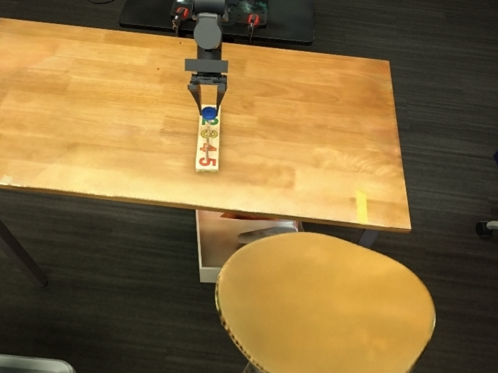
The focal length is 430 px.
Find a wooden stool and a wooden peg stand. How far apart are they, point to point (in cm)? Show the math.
Wooden stool: at (362, 298), depth ≈ 85.4 cm
Wooden peg stand: at (209, 141), depth ≈ 108.1 cm
Offset across the image ≈ 46.9 cm
Depth offset = 108.1 - 85.4 = 22.7 cm
Distance = √(offset across the image² + depth offset²) = √(46.9² + 22.7²) = 52.1 cm
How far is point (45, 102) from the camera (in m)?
1.137
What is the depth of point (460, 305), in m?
1.725
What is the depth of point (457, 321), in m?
1.687
